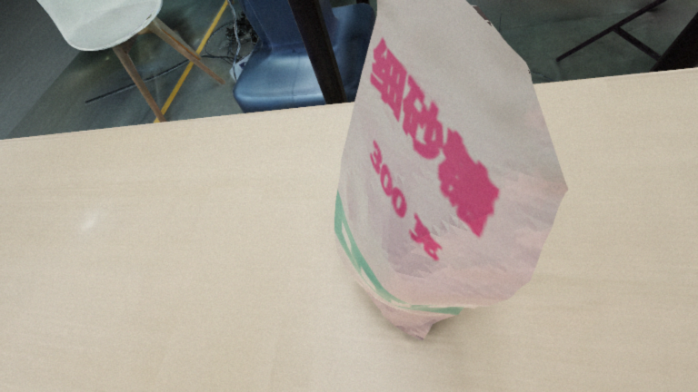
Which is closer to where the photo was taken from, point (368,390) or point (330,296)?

point (368,390)

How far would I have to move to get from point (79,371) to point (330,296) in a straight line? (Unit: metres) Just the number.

0.195

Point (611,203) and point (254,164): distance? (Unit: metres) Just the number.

0.274

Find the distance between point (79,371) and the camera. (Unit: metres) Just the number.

0.202

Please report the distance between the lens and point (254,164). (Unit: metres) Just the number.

0.262

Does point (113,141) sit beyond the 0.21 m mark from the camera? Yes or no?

Yes.

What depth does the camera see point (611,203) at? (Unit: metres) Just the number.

0.178

